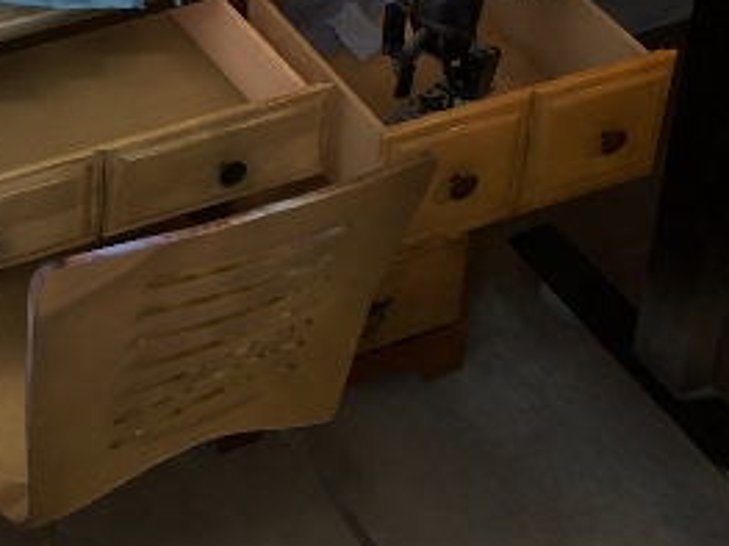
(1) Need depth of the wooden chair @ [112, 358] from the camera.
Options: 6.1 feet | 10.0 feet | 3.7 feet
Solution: 6.1 feet
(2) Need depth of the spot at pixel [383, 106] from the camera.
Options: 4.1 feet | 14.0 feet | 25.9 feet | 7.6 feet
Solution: 7.6 feet
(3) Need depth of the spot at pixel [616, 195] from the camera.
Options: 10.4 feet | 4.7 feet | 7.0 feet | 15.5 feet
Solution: 10.4 feet
